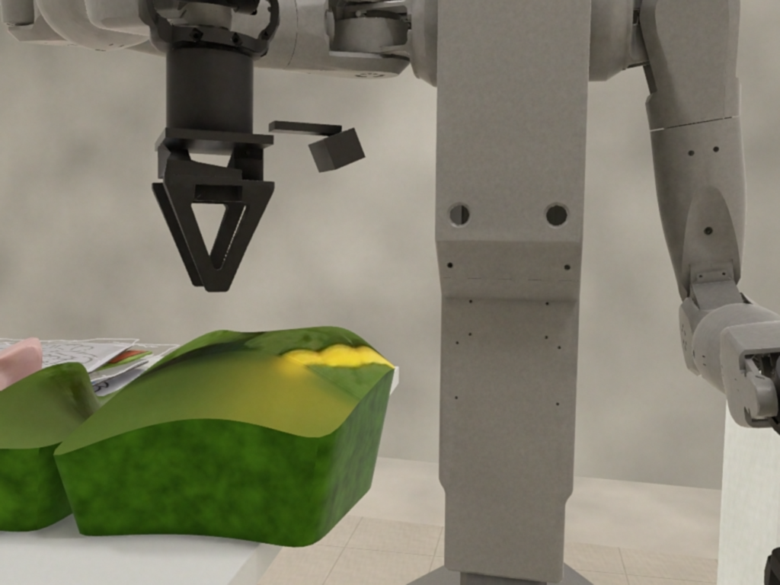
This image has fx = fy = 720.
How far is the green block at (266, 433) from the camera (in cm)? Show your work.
Physical size ≈ 13.2 cm
Edges: (82, 424), (380, 440)
Size in the image = √((380 − 82)² + (440 − 424)²) = 298 px
Depth = focal length × physical size / size in the image = 720 × 13.2 / 298 = 31.9 cm
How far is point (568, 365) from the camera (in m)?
0.955
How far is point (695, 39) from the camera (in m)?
0.910
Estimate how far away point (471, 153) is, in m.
0.902
